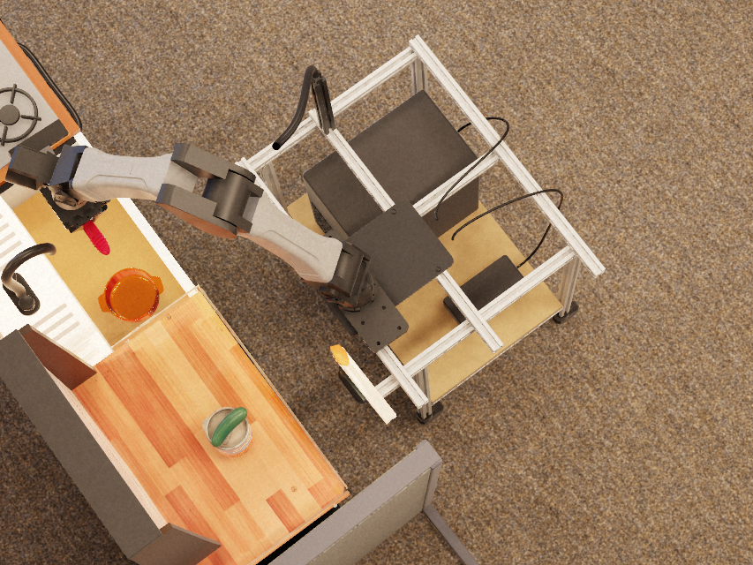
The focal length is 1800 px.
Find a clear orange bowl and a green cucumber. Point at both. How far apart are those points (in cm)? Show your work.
Clear orange bowl: pixel (135, 296), depth ≈ 290.5 cm
Green cucumber: pixel (233, 415), depth ≈ 264.9 cm
Gap in the image plane ≈ 25.6 cm
Depth gap = 290.5 - 264.9 = 25.6 cm
Total distance = √(gap in the image plane² + depth gap²) = √(25.6² + 25.6²) = 36.2 cm
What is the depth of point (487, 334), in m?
2.788
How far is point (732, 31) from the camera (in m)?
3.469
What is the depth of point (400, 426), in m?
3.283
